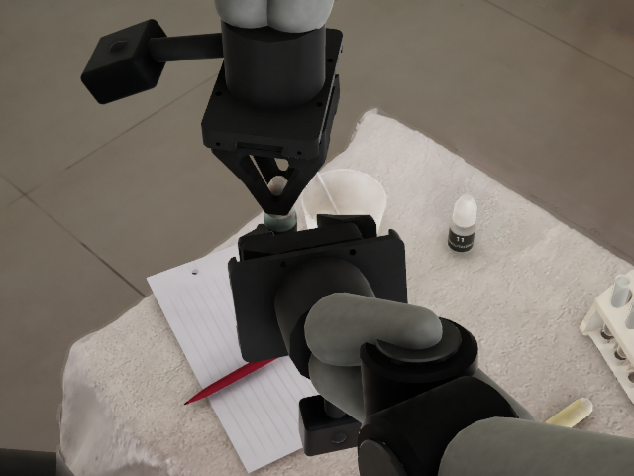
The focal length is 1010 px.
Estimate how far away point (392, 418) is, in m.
0.43
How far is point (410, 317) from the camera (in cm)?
48.3
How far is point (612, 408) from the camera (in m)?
0.76
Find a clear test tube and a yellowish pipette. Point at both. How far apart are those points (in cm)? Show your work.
Clear test tube: pixel (619, 295), depth ≈ 75.3 cm
Yellowish pipette: pixel (582, 410), depth ≈ 73.9 cm
Difference in the image plane ≈ 8.9 cm
Depth difference = 75.3 − 73.9 = 1.4 cm
Distance = √(difference in the image plane² + depth difference²) = √(8.9² + 1.4²) = 9.0 cm
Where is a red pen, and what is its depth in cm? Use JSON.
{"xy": [258, 365], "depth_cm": 77.2}
